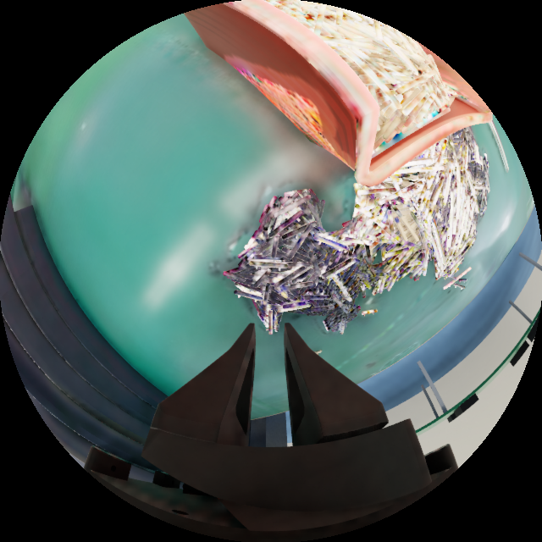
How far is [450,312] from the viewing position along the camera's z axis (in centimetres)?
13.0

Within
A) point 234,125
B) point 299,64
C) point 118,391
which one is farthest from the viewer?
point 118,391

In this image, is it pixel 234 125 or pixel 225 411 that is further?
pixel 234 125

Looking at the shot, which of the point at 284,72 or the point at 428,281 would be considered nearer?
the point at 284,72

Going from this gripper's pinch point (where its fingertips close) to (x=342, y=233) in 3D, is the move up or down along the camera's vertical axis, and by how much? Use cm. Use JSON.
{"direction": "up", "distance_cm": 5.6}

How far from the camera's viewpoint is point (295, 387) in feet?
0.274

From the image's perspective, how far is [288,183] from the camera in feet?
0.279

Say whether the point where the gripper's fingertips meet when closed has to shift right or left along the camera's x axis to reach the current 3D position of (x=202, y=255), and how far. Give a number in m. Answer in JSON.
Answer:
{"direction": "left", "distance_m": 0.038}

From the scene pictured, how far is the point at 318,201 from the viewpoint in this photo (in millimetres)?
87

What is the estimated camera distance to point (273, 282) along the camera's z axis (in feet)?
0.344

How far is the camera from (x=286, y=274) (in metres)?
0.102

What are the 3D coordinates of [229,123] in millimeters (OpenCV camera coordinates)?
(-20, -72, 70)

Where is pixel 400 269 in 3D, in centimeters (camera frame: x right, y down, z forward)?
(8.6, -0.1, 10.3)

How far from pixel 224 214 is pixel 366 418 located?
0.101 meters

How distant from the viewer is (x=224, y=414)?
0.037 m

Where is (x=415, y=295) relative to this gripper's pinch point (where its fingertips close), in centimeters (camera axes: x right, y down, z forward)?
(11.5, -1.7, 0.7)

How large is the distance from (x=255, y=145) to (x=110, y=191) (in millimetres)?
95

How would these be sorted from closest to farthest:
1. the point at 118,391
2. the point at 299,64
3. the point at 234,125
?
the point at 299,64
the point at 234,125
the point at 118,391

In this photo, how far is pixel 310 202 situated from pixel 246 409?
4.24 inches

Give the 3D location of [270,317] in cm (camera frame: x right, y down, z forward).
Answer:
(0.0, 2.8, 11.2)

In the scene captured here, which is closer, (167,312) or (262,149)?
(262,149)

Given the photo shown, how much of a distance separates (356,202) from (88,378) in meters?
0.270

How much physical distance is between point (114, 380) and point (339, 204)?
265mm

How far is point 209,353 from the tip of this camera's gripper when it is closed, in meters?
0.069

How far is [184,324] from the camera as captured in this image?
127 mm

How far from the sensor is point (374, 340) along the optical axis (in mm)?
137

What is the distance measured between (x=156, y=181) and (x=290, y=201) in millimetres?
74
